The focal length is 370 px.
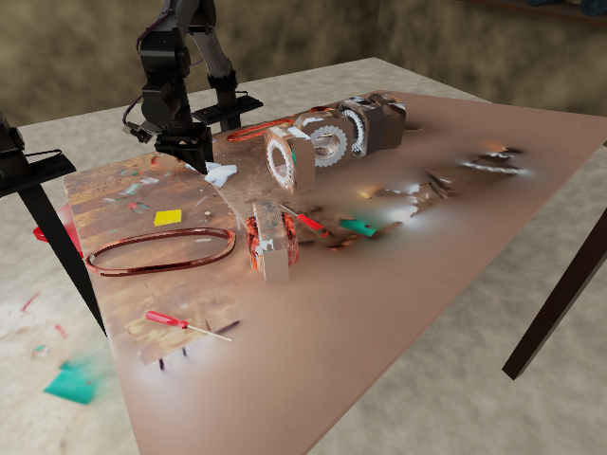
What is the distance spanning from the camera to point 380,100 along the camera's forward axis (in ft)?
3.165

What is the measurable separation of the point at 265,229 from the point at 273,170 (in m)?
0.324

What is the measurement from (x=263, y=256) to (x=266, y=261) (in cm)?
1.1

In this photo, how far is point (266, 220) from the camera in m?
0.611

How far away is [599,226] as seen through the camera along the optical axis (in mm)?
904

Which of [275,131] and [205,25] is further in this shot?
[205,25]

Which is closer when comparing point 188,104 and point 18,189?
point 188,104

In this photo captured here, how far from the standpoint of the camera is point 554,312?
3.578ft

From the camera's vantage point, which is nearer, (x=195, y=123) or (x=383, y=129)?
(x=195, y=123)

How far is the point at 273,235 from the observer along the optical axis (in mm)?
587

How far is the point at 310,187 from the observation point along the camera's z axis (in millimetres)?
852

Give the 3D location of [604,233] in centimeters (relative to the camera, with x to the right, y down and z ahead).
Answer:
(73.4, 1.5, 90.1)

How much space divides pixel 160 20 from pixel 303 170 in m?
0.405

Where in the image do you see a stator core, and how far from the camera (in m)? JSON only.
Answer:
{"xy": [283, 142], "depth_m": 0.799}

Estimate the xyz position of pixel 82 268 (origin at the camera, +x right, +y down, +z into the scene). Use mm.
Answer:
(-678, 127, 1135)

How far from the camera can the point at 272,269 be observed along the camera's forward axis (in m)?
0.609

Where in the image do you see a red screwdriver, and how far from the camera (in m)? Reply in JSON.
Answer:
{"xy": [308, 225], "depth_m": 0.756}

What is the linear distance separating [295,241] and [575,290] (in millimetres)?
868

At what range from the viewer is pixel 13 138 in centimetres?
84.1
